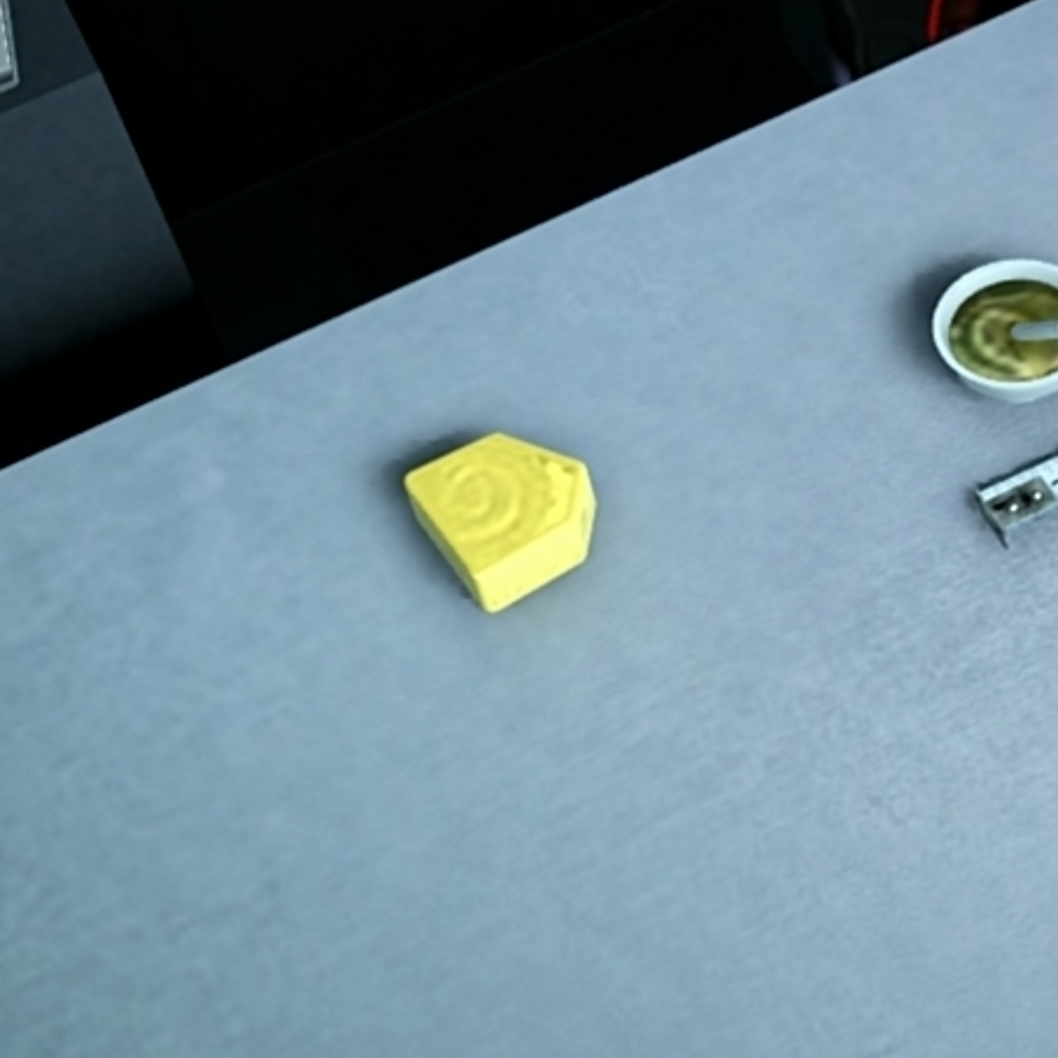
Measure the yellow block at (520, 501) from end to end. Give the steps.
True span ≈ 4.4 cm
Edge pixels: (439, 549), (584, 465)
Apparent span = √((584 − 439)² + (549 − 465)²) = 168 px
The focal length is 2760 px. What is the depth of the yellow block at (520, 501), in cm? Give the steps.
Depth = focal length × true span / apparent span = 2760 × 4.4 / 168 = 72.3 cm
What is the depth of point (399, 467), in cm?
74.6
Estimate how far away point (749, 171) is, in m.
0.791
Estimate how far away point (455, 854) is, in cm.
67.3
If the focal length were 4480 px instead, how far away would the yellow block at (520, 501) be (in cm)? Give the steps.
Depth = focal length × true span / apparent span = 4480 × 4.4 / 168 = 117.3 cm
